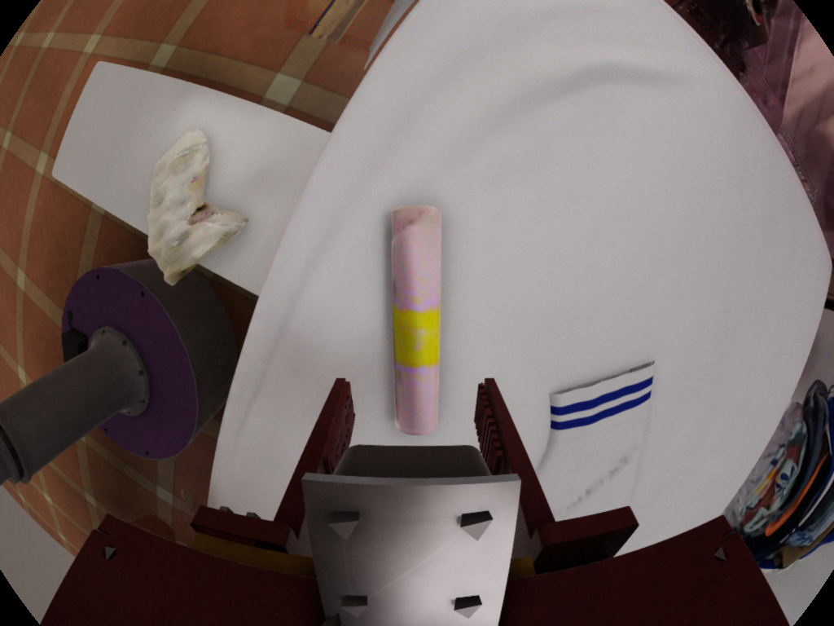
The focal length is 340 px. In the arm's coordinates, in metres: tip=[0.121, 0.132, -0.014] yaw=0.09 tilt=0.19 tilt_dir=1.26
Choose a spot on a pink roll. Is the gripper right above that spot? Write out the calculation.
Pink roll: at (412, 412)
Spot straight below the gripper: (406, 345)
Offset right in the image ≈ 0.004 m
Offset up in the image ≈ -0.048 m
Image right, in the arm's axes = (cos(yaw), sin(yaw)) = (cos(0.09), sin(0.09)) = (0.996, 0.090)
Image up, in the arm's axes = (-sin(yaw), cos(yaw)) = (-0.090, 0.996)
Move = offset right · image right + offset up · image up = 0.004 · (0.996, 0.090) + (-0.048) · (-0.090, 0.996) = (0.008, -0.047) m
Goal = tip + move = (0.121, 0.132) + (0.008, -0.047) = (0.129, 0.085) m
Length of the move = √(0.008² + (-0.047)²) = 0.048 m
Lined up (within 0.02 m)? 0.048 ≥ 0.02, so no
